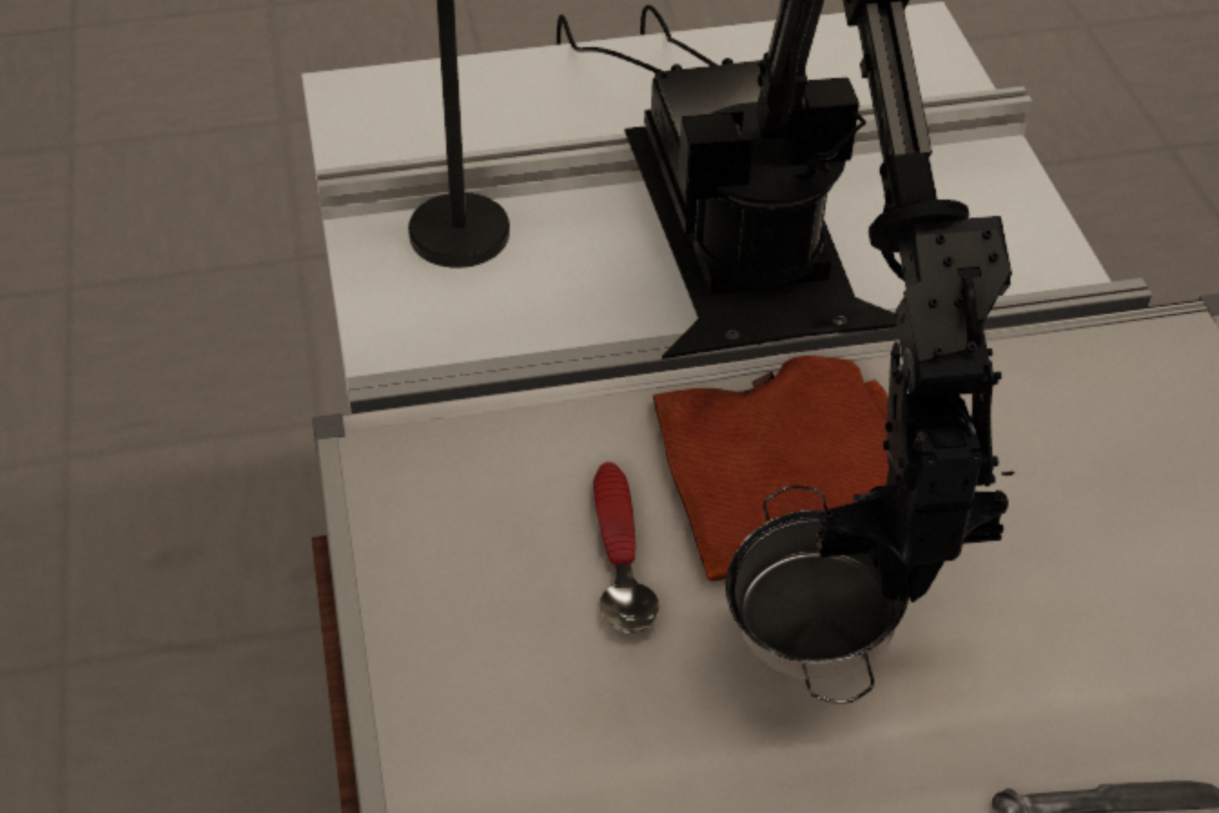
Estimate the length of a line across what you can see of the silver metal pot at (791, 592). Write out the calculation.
Real span: about 9.9 cm
Edge pixels: (749, 533), (876, 660)
Apparent span = sqrt((876 - 749)^2 + (660 - 533)^2) = 180 px
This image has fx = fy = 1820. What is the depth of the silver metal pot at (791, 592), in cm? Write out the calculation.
Depth = focal length * real span / apparent span = 1820 * 9.9 / 180 = 100.1 cm
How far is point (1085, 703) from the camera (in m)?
1.020
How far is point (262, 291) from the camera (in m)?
2.372
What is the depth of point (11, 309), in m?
2.357
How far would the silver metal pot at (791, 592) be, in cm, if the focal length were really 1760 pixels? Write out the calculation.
Depth = focal length * real span / apparent span = 1760 * 9.9 / 180 = 96.8 cm
